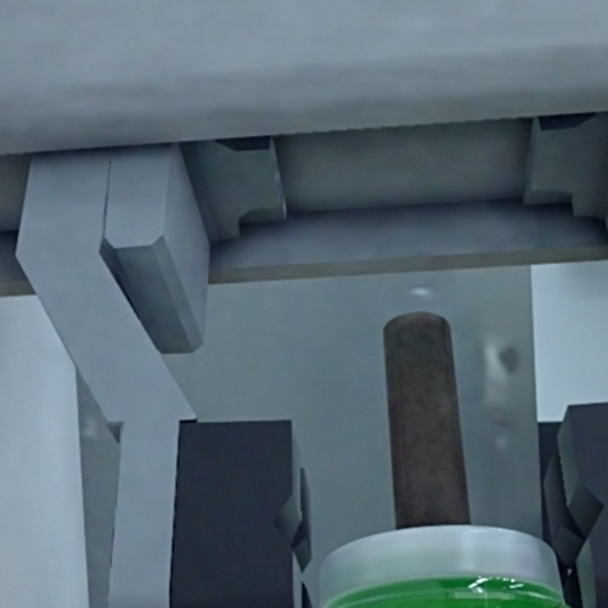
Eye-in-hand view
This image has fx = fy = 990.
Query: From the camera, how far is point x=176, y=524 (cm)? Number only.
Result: 7.8
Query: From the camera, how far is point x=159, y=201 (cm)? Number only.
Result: 9.3
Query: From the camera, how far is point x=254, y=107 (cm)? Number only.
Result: 9.2
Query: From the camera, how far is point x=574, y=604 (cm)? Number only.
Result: 8.3
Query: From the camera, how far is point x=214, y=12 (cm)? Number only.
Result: 9.4
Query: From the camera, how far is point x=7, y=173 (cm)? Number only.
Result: 11.2
